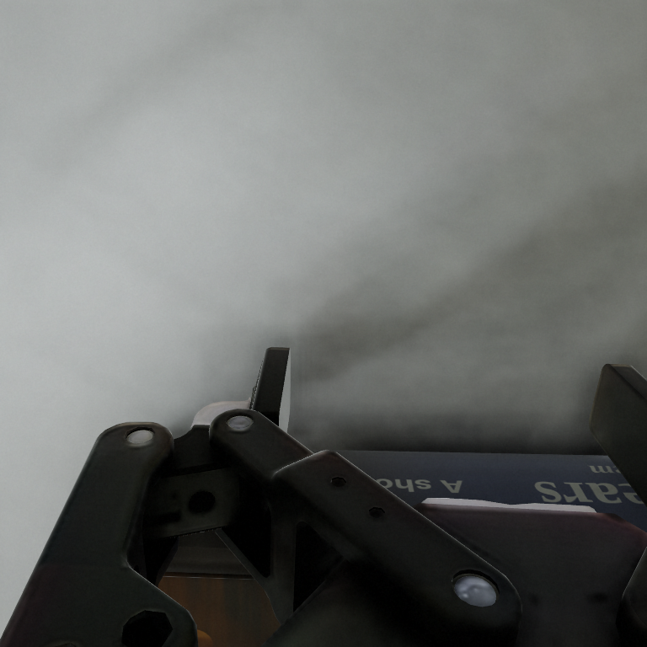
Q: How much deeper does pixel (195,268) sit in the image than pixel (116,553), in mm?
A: 80
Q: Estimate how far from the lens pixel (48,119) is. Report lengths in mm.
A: 146
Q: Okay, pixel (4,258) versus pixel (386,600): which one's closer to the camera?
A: pixel (386,600)
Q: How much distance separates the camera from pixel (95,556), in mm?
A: 79
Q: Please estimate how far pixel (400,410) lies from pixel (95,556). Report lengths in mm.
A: 113
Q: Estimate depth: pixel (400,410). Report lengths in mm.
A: 177
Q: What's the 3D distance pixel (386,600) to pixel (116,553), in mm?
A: 38
